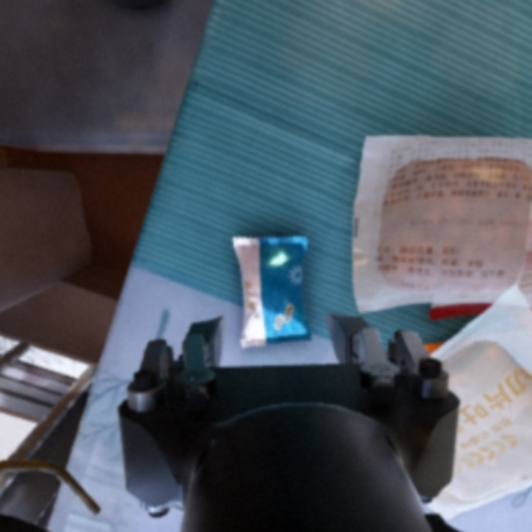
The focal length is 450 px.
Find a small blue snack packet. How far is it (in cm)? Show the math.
Position in the image: (271, 302)
Opposite edges: (269, 238), (275, 344)
Size in the image = √((275 − 269)² + (344 − 238)²) = 106 px
Real size ≈ 6.7 cm
Distance = focal length × real size ÷ size in the image = 450 × 6.7 ÷ 106 = 28.4 cm
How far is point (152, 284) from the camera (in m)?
0.287
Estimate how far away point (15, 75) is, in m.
0.626
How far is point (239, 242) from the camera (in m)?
0.272
